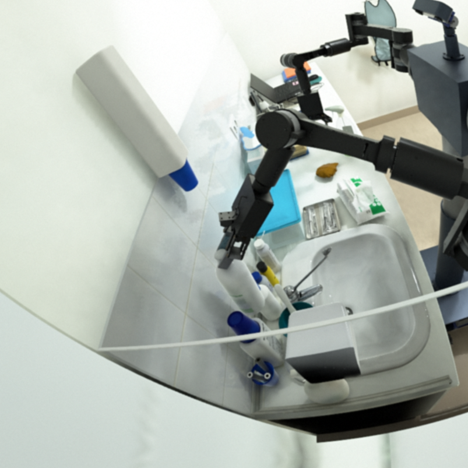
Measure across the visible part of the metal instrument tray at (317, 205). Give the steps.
True span ≈ 14.3 cm
Edge pixels: (304, 223), (337, 214)
Span in pixels = √((337 - 304)² + (223 - 214)²) = 34 px
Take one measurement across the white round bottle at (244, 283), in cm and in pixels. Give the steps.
True span ≈ 8.0 cm
Edge pixels: (227, 293), (254, 278)
Span in pixels = √((254 - 227)² + (293 - 278)²) = 31 px
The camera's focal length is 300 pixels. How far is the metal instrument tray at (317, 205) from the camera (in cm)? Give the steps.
Depth = focal length · true span / span in pixels = 300 · 14.3 / 34 = 126.2 cm
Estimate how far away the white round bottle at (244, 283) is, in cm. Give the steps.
Depth = focal length · true span / span in pixels = 300 · 8.0 / 31 = 77.4 cm
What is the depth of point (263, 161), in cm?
53.9
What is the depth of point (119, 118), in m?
0.61
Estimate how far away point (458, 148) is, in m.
0.63
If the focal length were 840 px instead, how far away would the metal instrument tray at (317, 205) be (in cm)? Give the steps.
Depth = focal length · true span / span in pixels = 840 · 14.3 / 34 = 353.3 cm
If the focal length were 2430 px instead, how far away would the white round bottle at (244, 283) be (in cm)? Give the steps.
Depth = focal length · true span / span in pixels = 2430 · 8.0 / 31 = 627.1 cm
